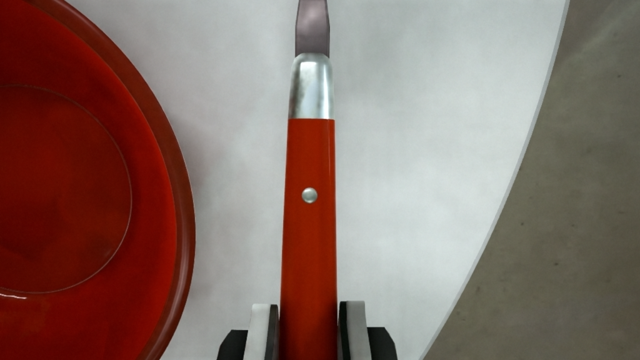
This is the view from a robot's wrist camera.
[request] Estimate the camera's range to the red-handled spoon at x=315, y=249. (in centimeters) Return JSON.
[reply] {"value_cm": 13.2}
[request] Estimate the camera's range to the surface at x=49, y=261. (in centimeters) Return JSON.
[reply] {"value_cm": 21.1}
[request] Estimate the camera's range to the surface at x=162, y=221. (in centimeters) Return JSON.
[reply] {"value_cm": 19.3}
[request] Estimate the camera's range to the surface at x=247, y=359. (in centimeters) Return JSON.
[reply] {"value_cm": 11.5}
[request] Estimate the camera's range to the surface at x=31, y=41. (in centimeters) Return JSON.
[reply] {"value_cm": 18.1}
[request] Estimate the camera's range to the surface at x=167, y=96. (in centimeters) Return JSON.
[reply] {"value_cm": 20.5}
